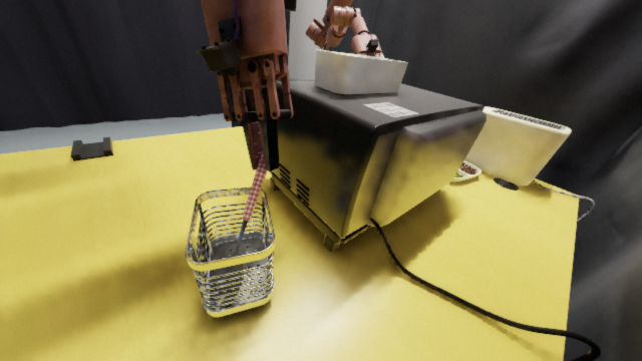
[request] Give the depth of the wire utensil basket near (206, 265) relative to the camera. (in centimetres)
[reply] 16.9 centimeters
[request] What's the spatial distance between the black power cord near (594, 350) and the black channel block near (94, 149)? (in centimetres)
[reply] 86.3 centimeters
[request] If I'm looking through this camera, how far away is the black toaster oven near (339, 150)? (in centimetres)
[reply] 24.4 centimeters
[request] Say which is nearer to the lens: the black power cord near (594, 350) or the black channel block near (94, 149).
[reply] The black power cord
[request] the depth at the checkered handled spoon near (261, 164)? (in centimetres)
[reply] 25.5 centimeters
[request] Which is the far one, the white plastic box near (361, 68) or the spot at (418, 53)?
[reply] The spot at (418, 53)
